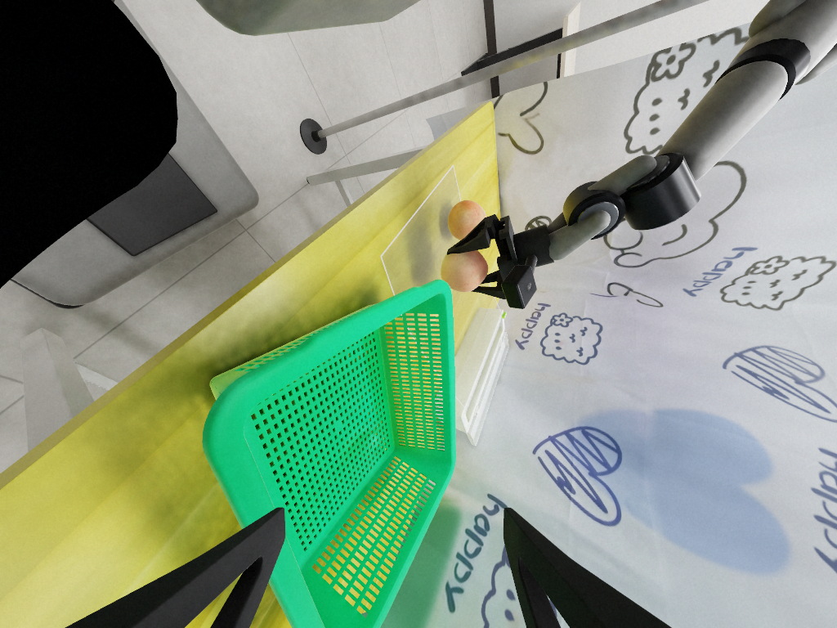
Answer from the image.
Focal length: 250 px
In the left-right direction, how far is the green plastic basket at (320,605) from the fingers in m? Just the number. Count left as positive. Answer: 0.099
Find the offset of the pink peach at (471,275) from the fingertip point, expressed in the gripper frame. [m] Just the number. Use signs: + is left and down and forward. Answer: -0.092, -0.126, 0.293
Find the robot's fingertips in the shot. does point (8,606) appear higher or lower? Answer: lower
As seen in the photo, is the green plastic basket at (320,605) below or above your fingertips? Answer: below
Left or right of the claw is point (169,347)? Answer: left
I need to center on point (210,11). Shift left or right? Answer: left
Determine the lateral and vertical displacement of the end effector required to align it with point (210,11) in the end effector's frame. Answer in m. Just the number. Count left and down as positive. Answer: 0.086, -0.224
